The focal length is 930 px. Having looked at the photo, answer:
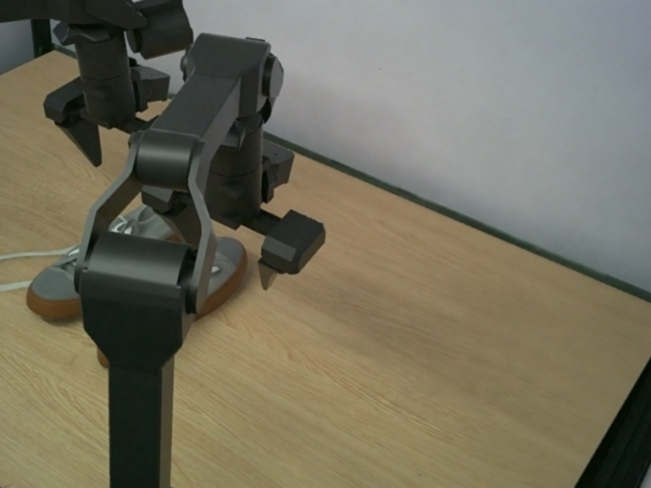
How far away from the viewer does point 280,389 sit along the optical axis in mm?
1069

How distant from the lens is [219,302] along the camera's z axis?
1161mm

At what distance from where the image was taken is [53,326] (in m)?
1.115

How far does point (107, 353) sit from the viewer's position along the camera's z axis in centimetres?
63.4

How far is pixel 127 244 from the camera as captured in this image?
0.607 m

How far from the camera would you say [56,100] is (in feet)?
3.687

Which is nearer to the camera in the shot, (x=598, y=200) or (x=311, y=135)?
(x=598, y=200)

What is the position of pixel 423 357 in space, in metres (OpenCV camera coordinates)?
(0.119, 0.137, 1.132)

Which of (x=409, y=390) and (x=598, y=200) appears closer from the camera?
(x=409, y=390)

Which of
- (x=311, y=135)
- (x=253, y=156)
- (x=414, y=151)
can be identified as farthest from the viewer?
(x=311, y=135)

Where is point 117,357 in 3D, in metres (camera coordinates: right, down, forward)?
(-0.142, 0.077, 0.634)

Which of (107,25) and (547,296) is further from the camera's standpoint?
(547,296)

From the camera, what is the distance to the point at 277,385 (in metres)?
1.073

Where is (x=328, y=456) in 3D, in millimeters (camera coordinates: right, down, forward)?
(3, 227, 998)

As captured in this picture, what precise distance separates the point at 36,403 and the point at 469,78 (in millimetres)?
693

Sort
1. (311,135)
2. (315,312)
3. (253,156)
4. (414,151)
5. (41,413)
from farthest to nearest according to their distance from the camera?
(311,135) > (414,151) > (315,312) > (41,413) > (253,156)

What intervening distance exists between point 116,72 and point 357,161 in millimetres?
489

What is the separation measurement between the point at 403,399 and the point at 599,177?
41.1 centimetres

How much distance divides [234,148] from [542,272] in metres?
0.626

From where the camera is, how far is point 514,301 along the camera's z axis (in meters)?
1.231

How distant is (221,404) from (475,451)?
285 mm

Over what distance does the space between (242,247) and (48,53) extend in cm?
68.9

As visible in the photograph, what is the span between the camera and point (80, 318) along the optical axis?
3.707ft
